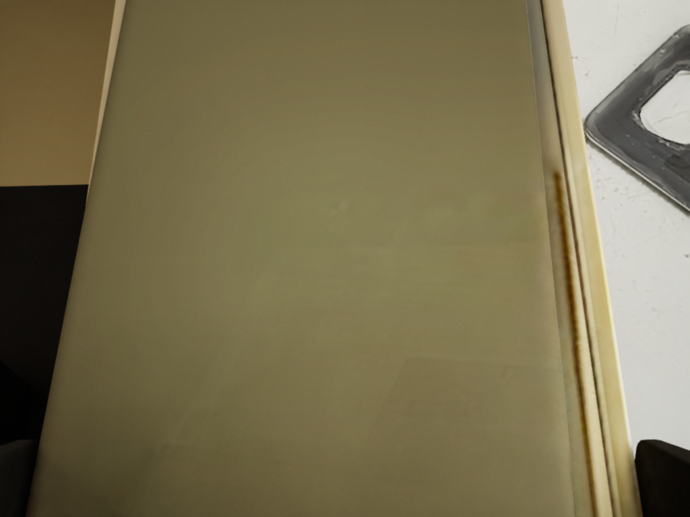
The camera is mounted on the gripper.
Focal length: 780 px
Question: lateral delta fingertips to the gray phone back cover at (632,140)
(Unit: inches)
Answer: 4.3 inches right, approximately.

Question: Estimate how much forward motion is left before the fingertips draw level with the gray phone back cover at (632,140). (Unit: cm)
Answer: About 20.2 centimeters.

